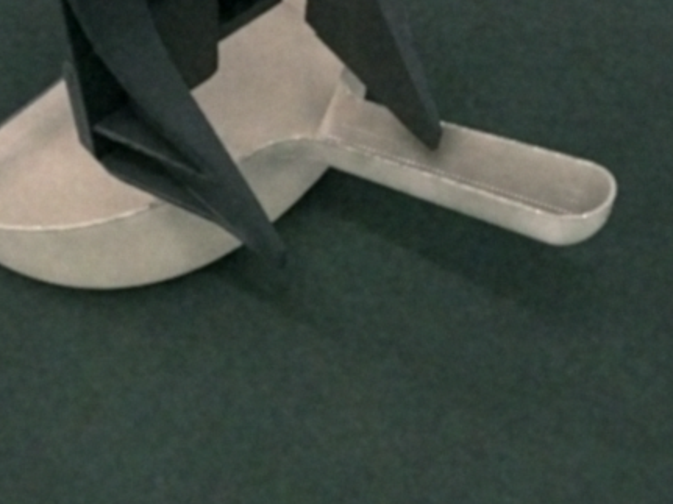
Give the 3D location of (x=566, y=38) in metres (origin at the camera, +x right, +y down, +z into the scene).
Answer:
(0.117, -0.109, 0.520)

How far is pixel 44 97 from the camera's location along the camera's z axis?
50.5 cm

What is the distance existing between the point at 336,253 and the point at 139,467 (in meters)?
0.124

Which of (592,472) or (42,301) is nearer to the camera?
(592,472)

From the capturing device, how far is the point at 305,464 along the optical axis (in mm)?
382

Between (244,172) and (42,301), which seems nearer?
(244,172)

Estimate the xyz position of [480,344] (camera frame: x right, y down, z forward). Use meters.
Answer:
(0.057, 0.037, 0.411)

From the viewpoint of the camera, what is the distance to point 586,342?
0.409 metres

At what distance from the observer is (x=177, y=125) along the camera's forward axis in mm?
316

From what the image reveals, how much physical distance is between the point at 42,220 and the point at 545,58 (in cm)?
25.7

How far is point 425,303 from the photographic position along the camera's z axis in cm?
42.4

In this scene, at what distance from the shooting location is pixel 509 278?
1.409ft

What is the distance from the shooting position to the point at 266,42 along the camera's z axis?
20.64 inches

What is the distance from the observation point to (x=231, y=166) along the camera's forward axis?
1.074 feet

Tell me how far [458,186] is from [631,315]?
0.368 feet

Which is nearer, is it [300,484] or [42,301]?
[300,484]

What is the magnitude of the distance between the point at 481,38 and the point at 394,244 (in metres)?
0.141

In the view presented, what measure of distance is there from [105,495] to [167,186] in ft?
0.386

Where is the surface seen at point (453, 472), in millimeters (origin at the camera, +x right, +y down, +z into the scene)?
(43, 81, 378)

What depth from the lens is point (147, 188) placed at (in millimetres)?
358

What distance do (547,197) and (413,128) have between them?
5.6cm
